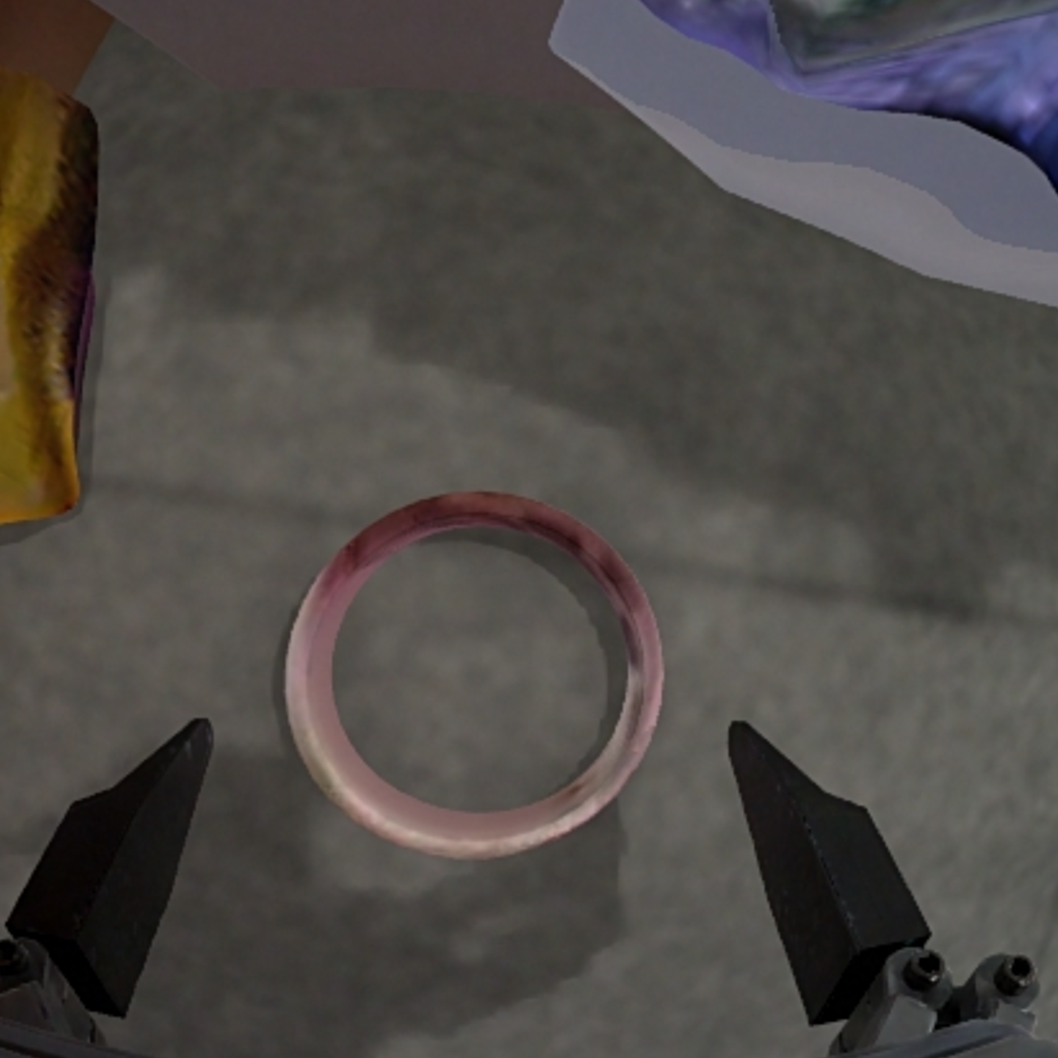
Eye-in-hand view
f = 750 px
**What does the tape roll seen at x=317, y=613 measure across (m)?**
roughly 0.081 m

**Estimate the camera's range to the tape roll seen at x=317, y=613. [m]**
It's about 0.148 m away.

